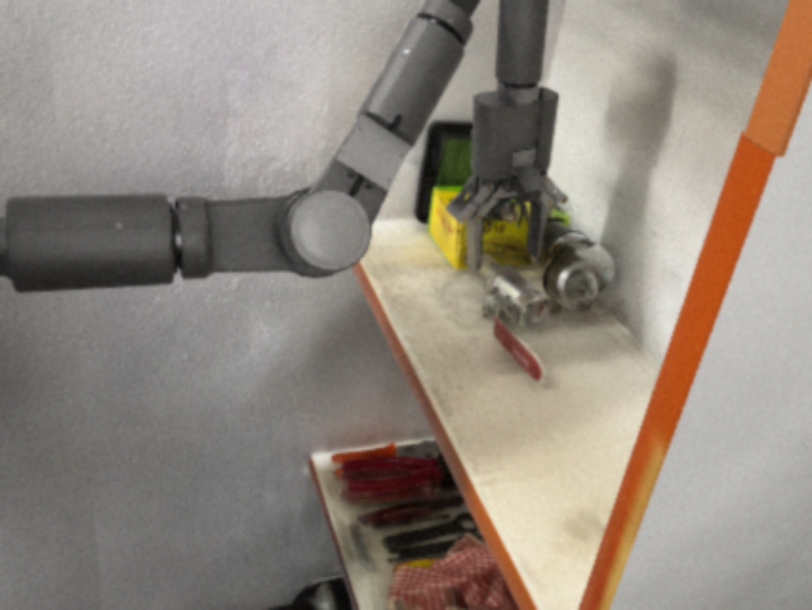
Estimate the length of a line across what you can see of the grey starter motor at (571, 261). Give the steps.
Actual span ≈ 8.4 cm
Edge pixels: (548, 295), (588, 238)
Span in the image = √((588 - 548)² + (295 - 238)²) = 70 px
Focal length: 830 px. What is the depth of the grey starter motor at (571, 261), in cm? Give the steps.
Distance = focal length × actual span / span in the image = 830 × 8.4 / 70 = 99.6 cm
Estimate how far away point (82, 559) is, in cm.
122.5
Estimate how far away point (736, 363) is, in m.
0.431
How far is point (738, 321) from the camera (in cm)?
41.4
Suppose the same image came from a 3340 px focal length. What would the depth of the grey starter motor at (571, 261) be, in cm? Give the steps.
Distance = focal length × actual span / span in the image = 3340 × 8.4 / 70 = 400.8 cm
